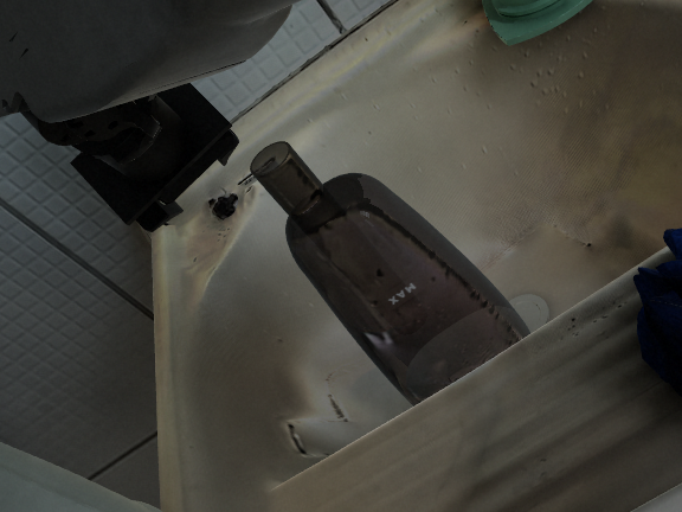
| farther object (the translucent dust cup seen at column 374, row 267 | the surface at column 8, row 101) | The translucent dust cup seen at column 374, row 267 |
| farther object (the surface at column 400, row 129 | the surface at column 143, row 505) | The surface at column 400, row 129 |
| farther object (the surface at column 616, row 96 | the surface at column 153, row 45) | The surface at column 616, row 96 |
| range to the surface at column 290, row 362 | 66 centimeters |
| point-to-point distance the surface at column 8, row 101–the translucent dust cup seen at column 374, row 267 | 25 centimeters |
